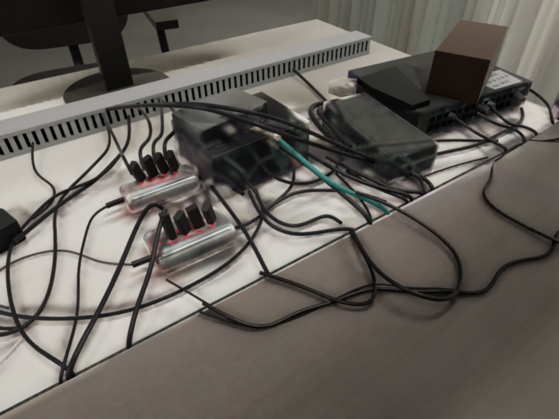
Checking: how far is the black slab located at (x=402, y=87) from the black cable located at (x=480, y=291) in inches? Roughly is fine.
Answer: 15
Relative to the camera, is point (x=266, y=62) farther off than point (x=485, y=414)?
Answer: yes
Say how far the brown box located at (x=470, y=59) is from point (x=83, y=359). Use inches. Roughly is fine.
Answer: 25
